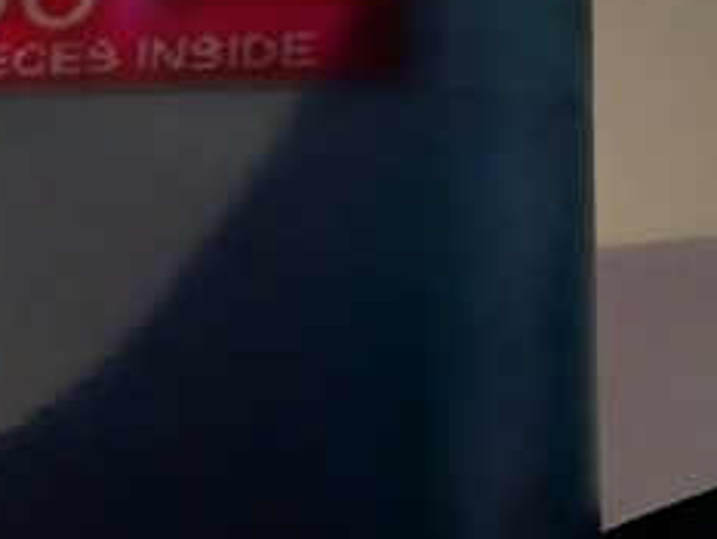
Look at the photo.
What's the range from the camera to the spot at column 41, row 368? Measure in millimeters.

The depth is 62 mm.

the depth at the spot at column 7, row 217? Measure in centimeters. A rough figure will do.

Roughly 6 cm.

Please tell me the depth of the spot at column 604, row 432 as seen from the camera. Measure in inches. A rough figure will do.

The depth is 8 in.

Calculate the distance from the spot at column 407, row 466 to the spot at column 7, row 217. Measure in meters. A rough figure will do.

Approximately 0.02 m.

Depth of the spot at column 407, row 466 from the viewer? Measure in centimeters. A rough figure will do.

Looks like 6 cm.

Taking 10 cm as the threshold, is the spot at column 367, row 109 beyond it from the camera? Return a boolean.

False

